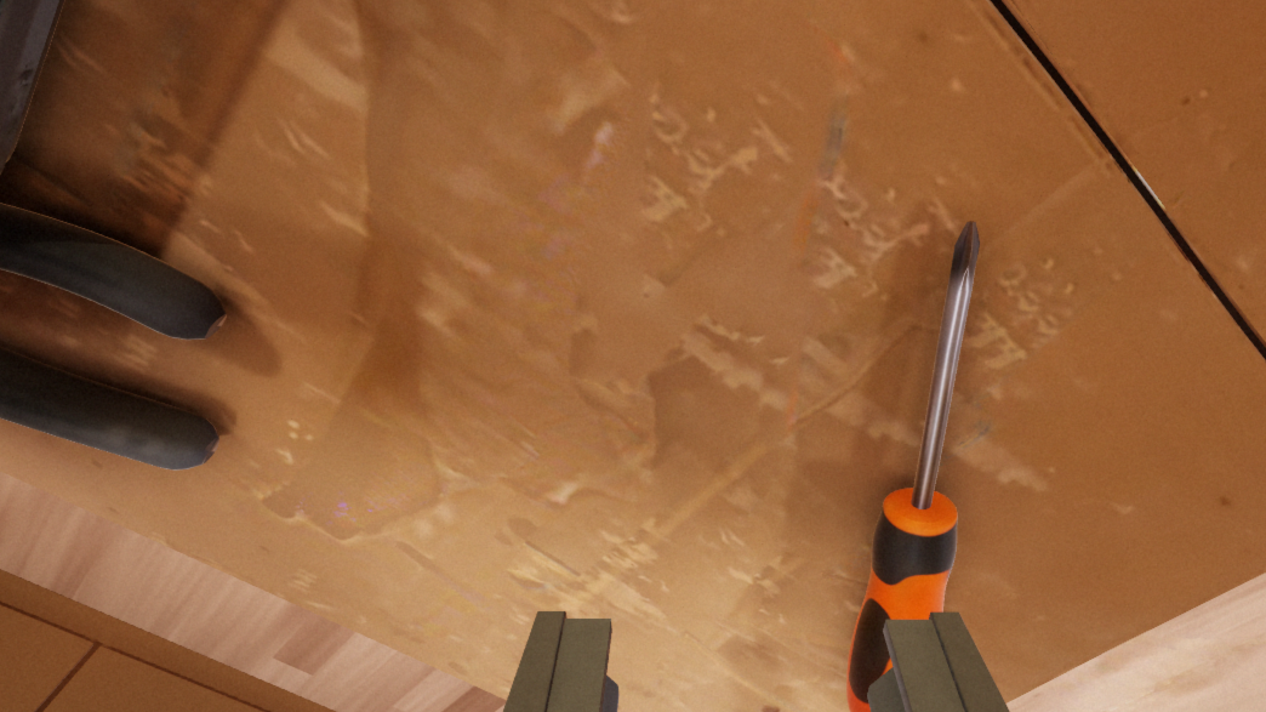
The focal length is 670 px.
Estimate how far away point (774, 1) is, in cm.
12.6
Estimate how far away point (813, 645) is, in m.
0.235
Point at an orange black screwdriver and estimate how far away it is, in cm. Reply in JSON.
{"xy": [923, 562], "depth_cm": 18.0}
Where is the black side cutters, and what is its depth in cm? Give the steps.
Pixel: (92, 403)
Edges: (48, 433), (70, 373)
Size in pixels = √((70 − 48)² + (433 − 373)²) = 64 px
Physical size ≈ 1.6 cm
Distance = focal length × physical size ÷ size in pixels = 670 × 1.6 ÷ 64 = 16.8 cm
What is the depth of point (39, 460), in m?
0.189
